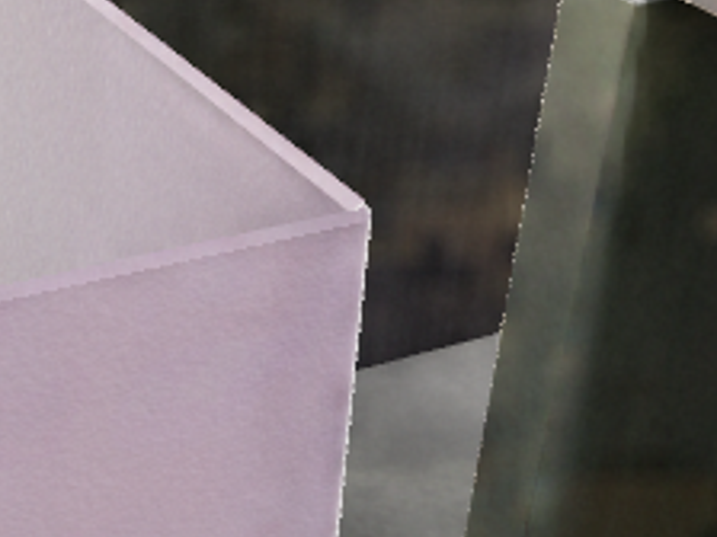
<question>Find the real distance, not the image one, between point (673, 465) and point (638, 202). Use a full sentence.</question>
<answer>The actual distance between point (673, 465) and point (638, 202) is close to 2.5 inches.</answer>
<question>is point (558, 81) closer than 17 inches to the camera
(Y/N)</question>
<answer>Y</answer>
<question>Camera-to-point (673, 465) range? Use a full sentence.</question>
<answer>The camera sees point (673, 465) at a depth of 10.8 inches.</answer>
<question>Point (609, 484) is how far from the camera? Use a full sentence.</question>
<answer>The z-distance from the camera to point (609, 484) is 10.5 inches.</answer>
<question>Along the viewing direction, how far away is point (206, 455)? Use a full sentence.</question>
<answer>The range from the camera to point (206, 455) is 10.4 inches.</answer>
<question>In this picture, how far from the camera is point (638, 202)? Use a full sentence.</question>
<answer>Measured from the camera, point (638, 202) is 9.2 inches away.</answer>
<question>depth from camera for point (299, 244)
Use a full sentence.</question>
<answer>Seen from the camera, point (299, 244) lies at a depth of 9.9 inches.</answer>
